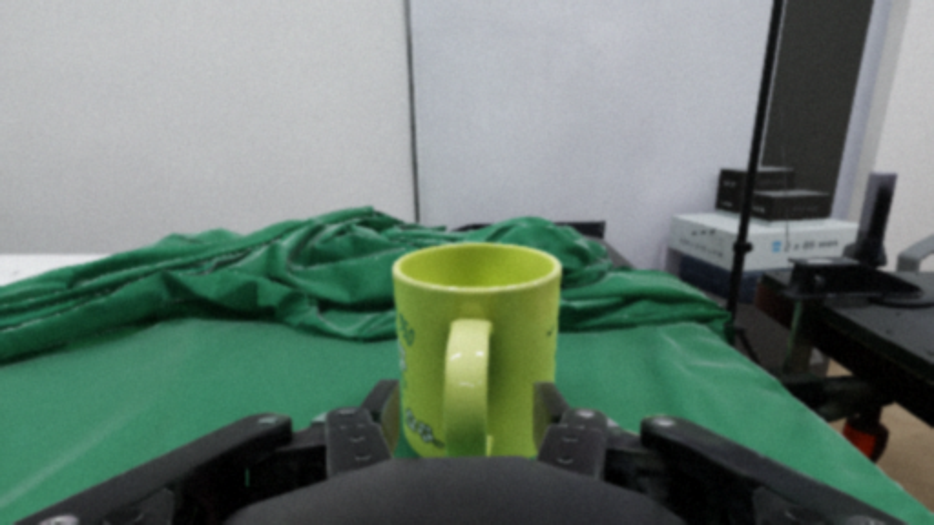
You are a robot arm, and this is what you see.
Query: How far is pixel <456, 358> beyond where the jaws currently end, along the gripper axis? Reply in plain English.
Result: Moving straight along its axis, the tool tip reaches the level of pixel <456, 358> after 10 mm.
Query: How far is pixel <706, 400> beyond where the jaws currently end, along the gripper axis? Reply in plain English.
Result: Moving straight along its axis, the tool tip reaches the level of pixel <706, 400> after 104 mm.
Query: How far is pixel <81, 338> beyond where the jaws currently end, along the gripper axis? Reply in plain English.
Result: Moving straight along its axis, the tool tip reaches the level of pixel <81, 338> after 200 mm.
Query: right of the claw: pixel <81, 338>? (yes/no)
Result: No
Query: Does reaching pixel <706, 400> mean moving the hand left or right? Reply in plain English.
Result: In this image, pixel <706, 400> sits on the gripper's right.
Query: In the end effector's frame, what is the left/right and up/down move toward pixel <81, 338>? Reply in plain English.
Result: To center pixel <81, 338> on the tool axis, the gripper moves 304 mm left and 11 mm down.
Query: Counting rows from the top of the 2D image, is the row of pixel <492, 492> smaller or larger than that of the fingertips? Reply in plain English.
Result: The row number is larger for pixel <492, 492>.
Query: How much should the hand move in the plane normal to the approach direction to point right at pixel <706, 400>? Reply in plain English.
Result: To line the gripper up with pixel <706, 400> in its own frame, it should move 141 mm right and 30 mm down.
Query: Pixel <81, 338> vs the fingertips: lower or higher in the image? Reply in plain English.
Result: In the image, pixel <81, 338> appears higher than the fingertips.
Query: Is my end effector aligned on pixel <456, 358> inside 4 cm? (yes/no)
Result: Yes
